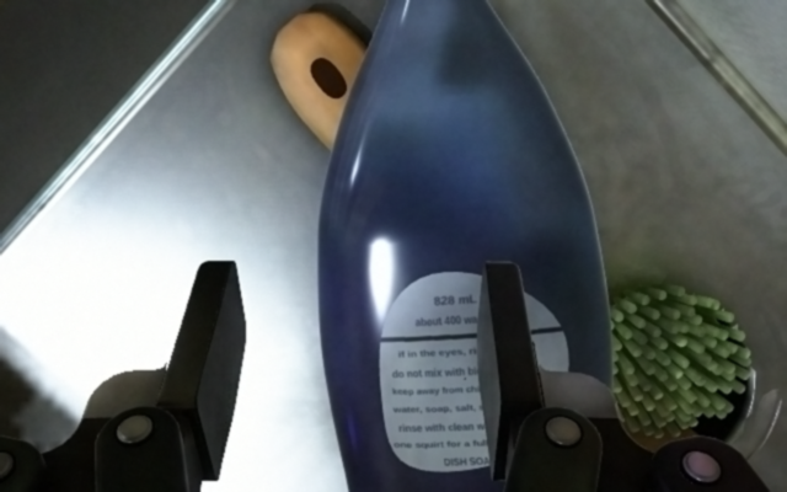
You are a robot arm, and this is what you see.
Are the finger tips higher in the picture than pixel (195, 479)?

yes

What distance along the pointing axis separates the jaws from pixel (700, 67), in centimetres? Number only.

17

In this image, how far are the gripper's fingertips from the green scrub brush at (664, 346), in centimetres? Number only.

18

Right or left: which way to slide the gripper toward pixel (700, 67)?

right

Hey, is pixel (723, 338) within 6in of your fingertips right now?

no

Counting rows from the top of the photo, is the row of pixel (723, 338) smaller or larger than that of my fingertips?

larger

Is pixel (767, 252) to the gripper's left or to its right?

right

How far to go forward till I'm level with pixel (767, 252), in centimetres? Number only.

14

